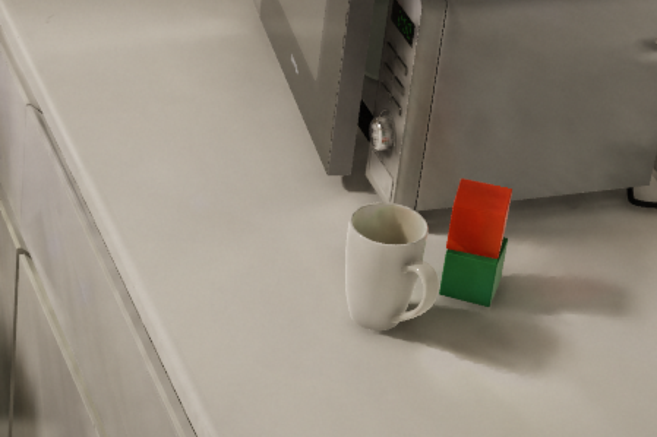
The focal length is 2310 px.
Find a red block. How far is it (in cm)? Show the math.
Pixel: (466, 233)
Opposite edges: (471, 254), (485, 182)
Span in pixels = √((485 - 471)² + (254 - 182)²) = 73 px
Real span ≈ 6.8 cm
Distance from the camera = focal length · real span / span in pixels = 2310 · 6.8 / 73 = 215.2 cm
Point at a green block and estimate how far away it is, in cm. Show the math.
Pixel: (468, 284)
Opposite edges: (444, 262), (501, 273)
Span in pixels = √((501 - 444)² + (273 - 262)²) = 58 px
Real span ≈ 5.6 cm
Distance from the camera = focal length · real span / span in pixels = 2310 · 5.6 / 58 = 223.0 cm
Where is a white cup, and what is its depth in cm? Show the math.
Pixel: (394, 250)
Opposite edges: (392, 203), (392, 327)
Span in pixels = 327 - 203 = 124 px
Real span ≈ 11.3 cm
Distance from the camera = focal length · real span / span in pixels = 2310 · 11.3 / 124 = 210.5 cm
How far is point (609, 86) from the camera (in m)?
2.240
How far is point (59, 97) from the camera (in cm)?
235.2
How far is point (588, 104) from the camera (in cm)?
224.3
